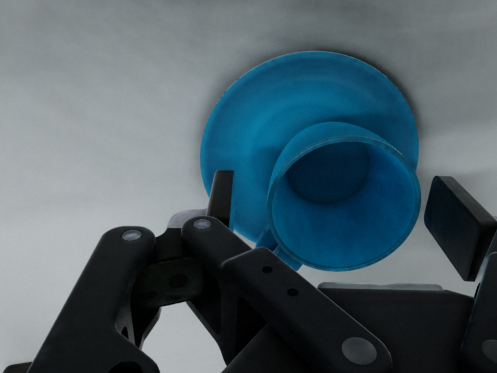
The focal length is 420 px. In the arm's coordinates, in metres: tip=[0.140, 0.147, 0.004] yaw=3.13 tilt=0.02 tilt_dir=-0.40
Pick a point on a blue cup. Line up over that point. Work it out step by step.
Blue cup: pixel (350, 178)
Spot straight below the gripper: (319, 160)
Error right in the image ≈ 0.015 m
Error up in the image ≈ -0.009 m
Image right, in the arm's axes = (cos(yaw), sin(yaw)) = (cos(3.13), sin(3.13)) = (-1.000, 0.012)
Image up, in the arm's axes = (-sin(yaw), cos(yaw)) = (-0.012, -1.000)
Move = error right · image right + error up · image up = 0.015 · (-1.000, 0.012) + (-0.009) · (-0.012, -1.000) = (-0.015, 0.009) m
Target = tip + move = (0.140, 0.147) + (-0.015, 0.009) = (0.125, 0.156) m
Length of the move = √((-0.015)² + 0.009²) = 0.017 m
Lined up to begin with (within 0.02 m)? 0.017 < 0.02, so yes
